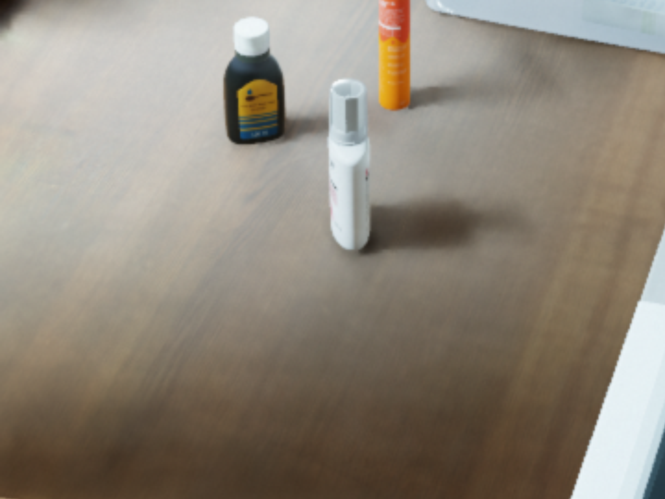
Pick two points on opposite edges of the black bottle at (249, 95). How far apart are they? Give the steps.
Actual size ≈ 5.1 cm
Opposite edges: (223, 95), (284, 95)
Size in the image = 284 - 223 = 61 px
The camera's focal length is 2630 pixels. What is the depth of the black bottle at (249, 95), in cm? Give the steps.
Depth = focal length × actual size / size in the image = 2630 × 5.1 / 61 = 219.9 cm
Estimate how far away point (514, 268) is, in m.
2.159
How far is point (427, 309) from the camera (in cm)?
211.3
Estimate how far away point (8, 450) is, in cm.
196.3
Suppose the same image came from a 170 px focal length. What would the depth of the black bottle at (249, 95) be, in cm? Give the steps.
Depth = focal length × actual size / size in the image = 170 × 5.1 / 61 = 14.2 cm
